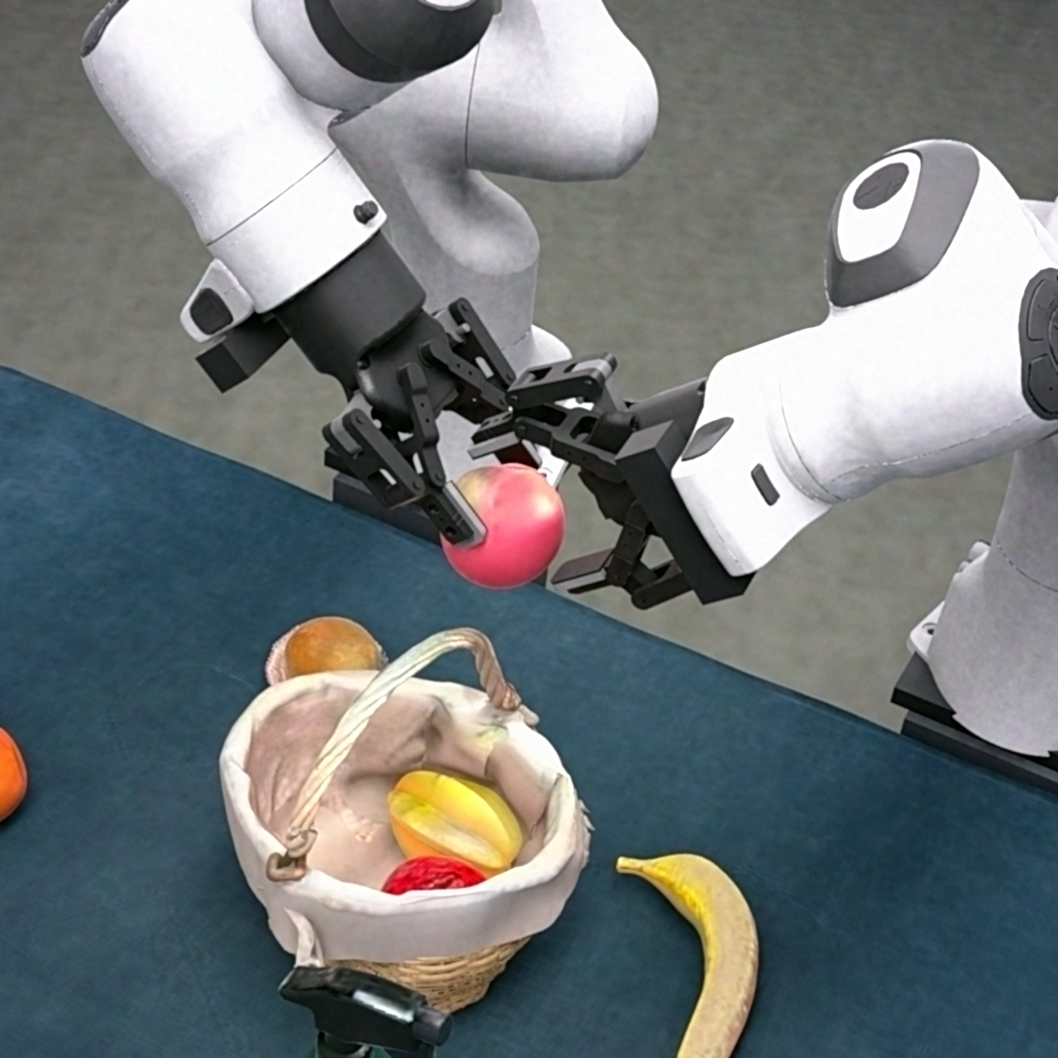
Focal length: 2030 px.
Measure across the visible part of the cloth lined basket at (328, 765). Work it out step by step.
Real size ≈ 22.7 cm
Opposite edges: (322, 672), (489, 981)
Size in pixels = √((489 - 322)² + (981 - 672)²) = 351 px
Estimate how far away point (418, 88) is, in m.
1.417
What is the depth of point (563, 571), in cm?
115.0
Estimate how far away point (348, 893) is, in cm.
117.1
